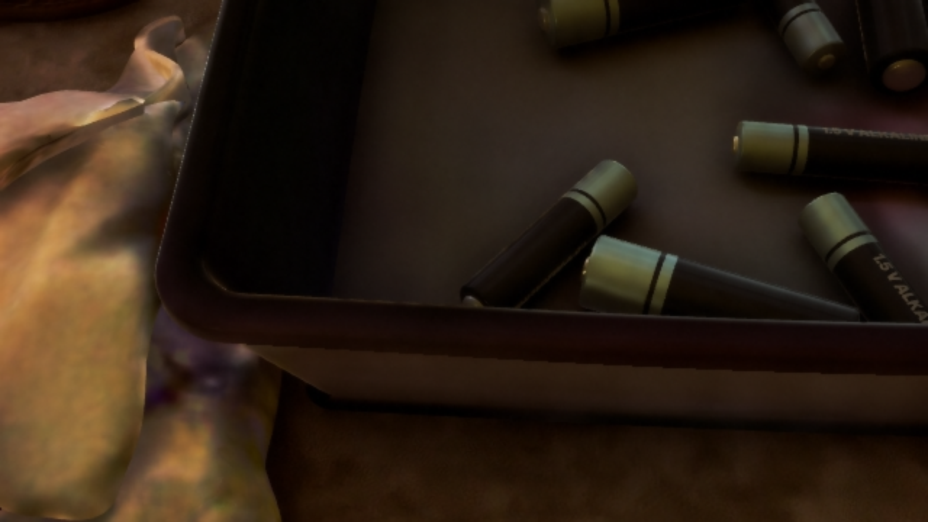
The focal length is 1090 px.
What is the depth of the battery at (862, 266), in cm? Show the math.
Real size ≈ 1.0 cm
Endpoints: (840, 284), (884, 250)
Size in the image = sqrt((884 - 840)^2 + (284 - 250)^2) = 56 px
Depth = focal length * real size / size in the image = 1090 * 1.0 / 56 = 19.5 cm
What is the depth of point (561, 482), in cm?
19.7
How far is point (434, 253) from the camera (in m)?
0.218
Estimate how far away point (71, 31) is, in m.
0.270
